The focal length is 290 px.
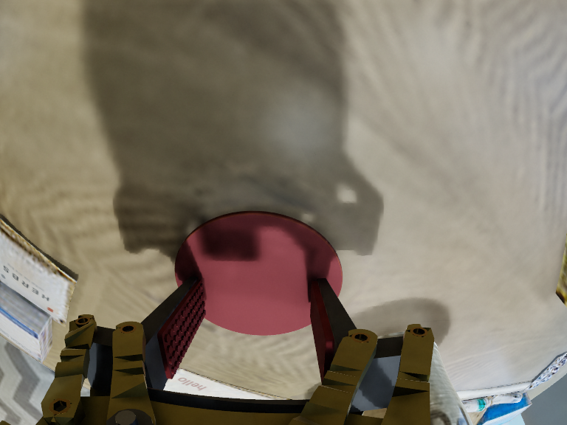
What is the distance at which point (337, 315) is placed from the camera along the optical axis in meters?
0.106

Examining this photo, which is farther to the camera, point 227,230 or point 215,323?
point 215,323

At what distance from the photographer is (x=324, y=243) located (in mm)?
135

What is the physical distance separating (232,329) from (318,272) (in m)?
0.069

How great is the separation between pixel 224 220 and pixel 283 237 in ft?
0.091

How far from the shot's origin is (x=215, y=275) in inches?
5.72

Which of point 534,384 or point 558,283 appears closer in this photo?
point 558,283

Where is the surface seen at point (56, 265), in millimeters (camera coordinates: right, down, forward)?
(-144, 34, 145)

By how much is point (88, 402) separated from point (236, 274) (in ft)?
0.323

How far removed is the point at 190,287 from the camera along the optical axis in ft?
0.434

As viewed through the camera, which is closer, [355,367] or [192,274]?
[355,367]

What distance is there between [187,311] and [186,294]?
0.036ft

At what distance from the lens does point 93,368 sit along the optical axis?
0.079 meters

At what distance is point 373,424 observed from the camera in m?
0.051

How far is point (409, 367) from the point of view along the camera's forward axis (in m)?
0.065

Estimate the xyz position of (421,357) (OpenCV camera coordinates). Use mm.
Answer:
(38, 40, 69)

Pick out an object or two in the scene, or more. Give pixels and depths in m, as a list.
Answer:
- blister pack [558,361]: 0.254 m
- white rectangular packet [30,264]: 0.144 m
- long white strip [469,395]: 0.259 m
- small white tube [500,400]: 0.289 m
- red round coaster [269,277]: 0.146 m

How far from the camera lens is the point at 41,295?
15.6 cm
